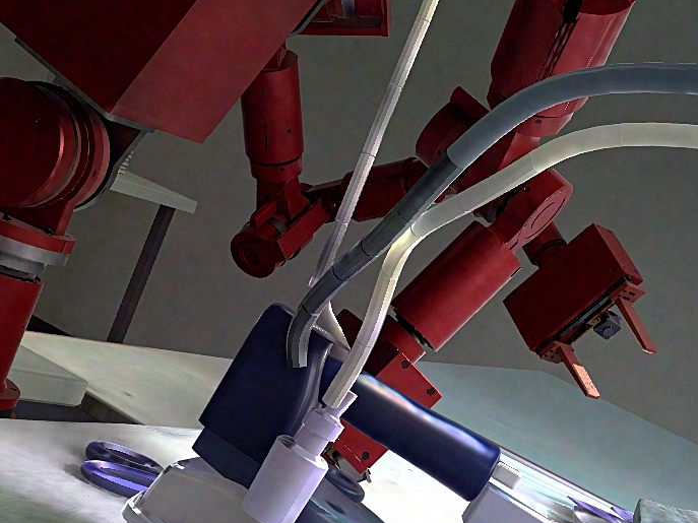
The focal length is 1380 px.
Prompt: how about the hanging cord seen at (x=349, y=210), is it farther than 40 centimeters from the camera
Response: Yes.

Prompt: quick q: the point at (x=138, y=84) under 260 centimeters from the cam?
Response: Yes.

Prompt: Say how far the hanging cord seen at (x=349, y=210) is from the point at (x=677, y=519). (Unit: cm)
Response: That's roughly 79.3 centimeters.

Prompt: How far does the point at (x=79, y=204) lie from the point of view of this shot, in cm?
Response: It's 127.5 centimeters away.

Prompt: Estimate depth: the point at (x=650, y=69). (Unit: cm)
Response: The point at (x=650, y=69) sits about 51.9 centimeters away.

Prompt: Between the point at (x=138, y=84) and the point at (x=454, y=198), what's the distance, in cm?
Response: They're about 52.3 centimeters apart.

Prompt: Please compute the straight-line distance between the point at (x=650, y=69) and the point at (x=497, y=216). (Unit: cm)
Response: Straight line: 45.0 centimeters.

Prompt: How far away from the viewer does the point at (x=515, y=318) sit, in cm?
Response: Looks like 157.8 centimeters.

